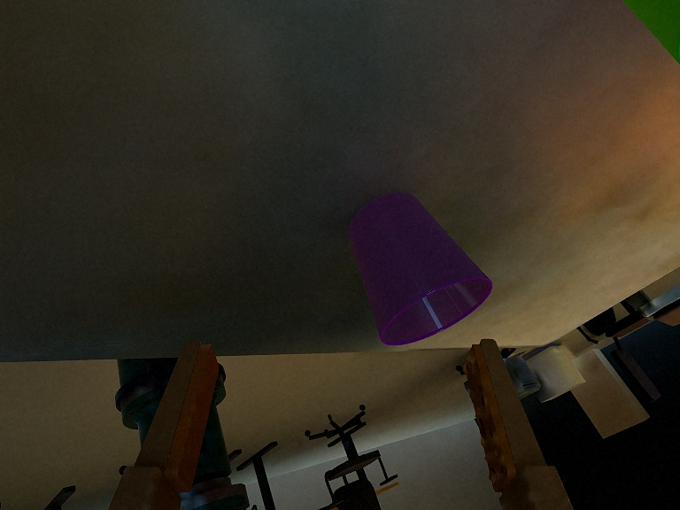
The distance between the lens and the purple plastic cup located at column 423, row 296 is 24.2 centimetres.
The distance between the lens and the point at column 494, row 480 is 10.2 centimetres.
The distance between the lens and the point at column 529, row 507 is 8.9 centimetres.
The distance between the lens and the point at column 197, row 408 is 10.9 centimetres.
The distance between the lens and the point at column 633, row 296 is 122.6 centimetres.
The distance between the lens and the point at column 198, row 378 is 11.3 centimetres.
